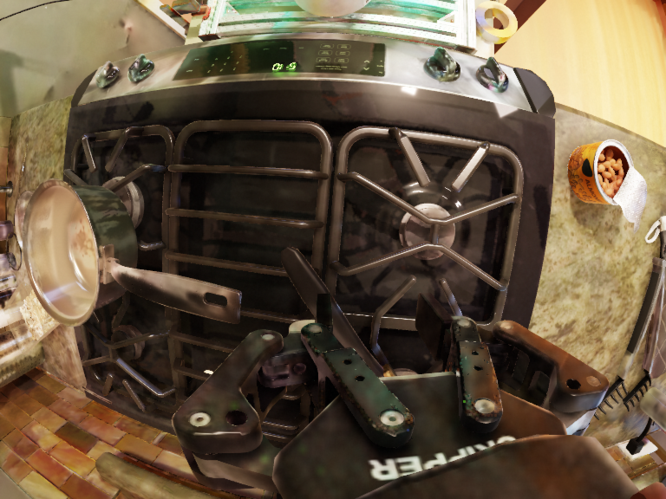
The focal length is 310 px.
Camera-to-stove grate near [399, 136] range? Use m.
0.305 metres
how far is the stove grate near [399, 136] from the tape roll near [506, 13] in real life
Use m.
0.420 metres
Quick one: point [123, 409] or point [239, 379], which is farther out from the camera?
Point [123, 409]
